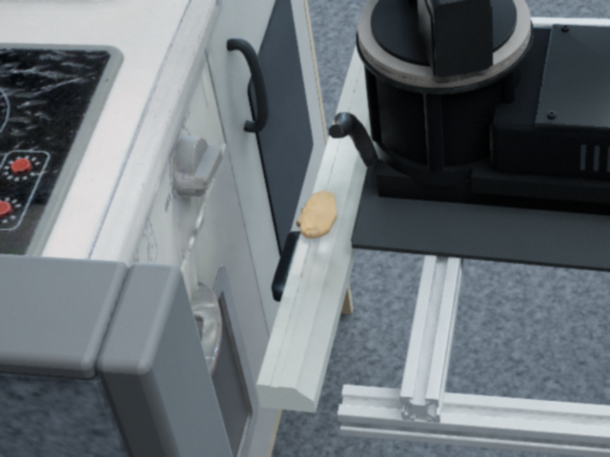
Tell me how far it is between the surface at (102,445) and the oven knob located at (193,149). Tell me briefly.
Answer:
Around 485 mm.
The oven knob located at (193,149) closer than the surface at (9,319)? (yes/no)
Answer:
No.
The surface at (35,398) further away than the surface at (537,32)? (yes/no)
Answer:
No.
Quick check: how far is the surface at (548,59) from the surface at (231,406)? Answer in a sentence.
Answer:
The distance is about 445 mm.
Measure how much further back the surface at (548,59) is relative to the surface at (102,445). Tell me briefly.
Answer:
Roughly 316 mm farther from the camera.
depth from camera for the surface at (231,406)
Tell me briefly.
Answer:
About 1107 mm from the camera.
